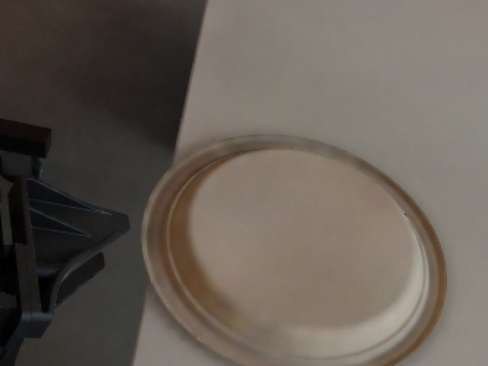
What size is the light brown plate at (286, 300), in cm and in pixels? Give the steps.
True span: about 22.9 cm
Opposite edges: (154, 189), (433, 328)
Span in pixels = sqrt((433 - 154)^2 + (328 - 189)^2) = 312 px
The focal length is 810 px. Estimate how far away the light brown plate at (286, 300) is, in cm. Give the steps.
Distance = focal length * true span / span in pixels = 810 * 22.9 / 312 = 59.5 cm
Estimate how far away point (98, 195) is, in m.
1.527
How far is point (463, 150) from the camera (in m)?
0.734
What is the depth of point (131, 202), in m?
1.539
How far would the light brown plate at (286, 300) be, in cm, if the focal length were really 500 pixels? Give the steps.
Distance = focal length * true span / span in pixels = 500 * 22.9 / 312 = 36.7 cm
